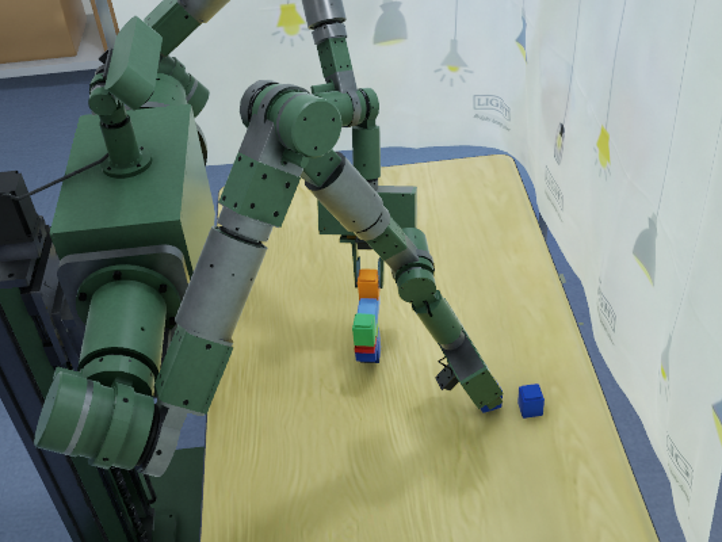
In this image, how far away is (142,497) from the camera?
1.843m

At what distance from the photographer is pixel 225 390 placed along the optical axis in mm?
1524

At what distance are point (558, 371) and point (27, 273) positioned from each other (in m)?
0.823

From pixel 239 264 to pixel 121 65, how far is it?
0.982 feet

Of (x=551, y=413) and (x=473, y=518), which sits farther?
(x=551, y=413)

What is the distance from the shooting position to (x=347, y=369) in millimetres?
1540

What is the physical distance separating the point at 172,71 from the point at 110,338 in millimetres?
631

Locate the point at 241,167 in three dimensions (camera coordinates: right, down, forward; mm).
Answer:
(-129, -112, 1009)

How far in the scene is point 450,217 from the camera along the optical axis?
1815mm

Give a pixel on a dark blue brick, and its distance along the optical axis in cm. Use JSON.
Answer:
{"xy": [526, 403], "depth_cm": 141.4}

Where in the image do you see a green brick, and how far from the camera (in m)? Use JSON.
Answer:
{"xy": [367, 321], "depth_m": 1.449}

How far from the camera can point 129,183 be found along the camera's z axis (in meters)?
1.219

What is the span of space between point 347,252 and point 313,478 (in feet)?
1.674

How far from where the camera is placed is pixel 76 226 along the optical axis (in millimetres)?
1159

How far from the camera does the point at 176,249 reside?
3.777ft

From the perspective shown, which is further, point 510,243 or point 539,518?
point 510,243

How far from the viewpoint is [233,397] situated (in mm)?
1512

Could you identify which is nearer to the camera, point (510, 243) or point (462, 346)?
point (462, 346)

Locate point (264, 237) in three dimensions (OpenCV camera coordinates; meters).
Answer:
(-0.105, -0.036, 1.020)
